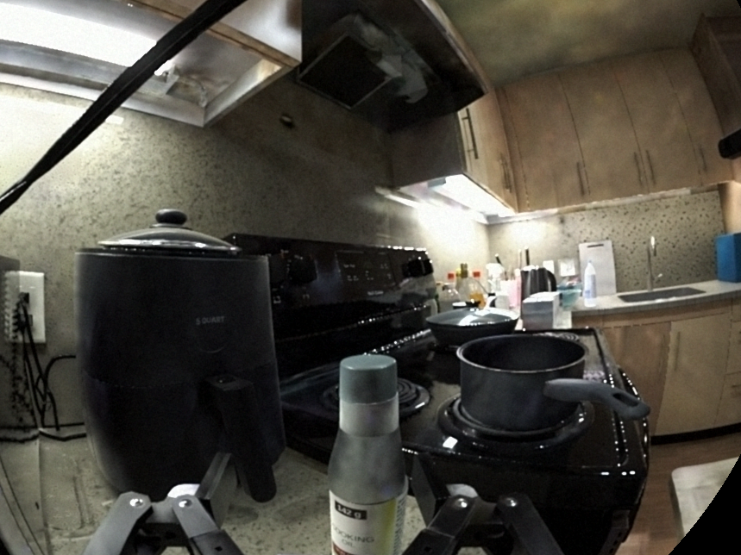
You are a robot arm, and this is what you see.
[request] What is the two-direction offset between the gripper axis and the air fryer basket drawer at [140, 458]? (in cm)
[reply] 18.4 cm to the left, 10.7 cm down.
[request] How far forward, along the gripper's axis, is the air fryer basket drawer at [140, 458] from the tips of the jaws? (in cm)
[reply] 10.6 cm.
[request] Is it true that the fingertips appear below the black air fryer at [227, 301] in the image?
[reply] Yes.
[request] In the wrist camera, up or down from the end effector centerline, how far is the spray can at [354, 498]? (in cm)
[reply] 4.3 cm down.
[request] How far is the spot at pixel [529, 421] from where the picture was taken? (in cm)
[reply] 27.4 cm.
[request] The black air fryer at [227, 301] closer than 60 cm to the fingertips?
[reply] Yes.
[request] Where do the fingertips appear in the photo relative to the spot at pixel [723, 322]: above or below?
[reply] Below.
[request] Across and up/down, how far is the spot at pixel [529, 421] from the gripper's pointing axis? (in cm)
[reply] 23.4 cm to the right, 9.1 cm down.
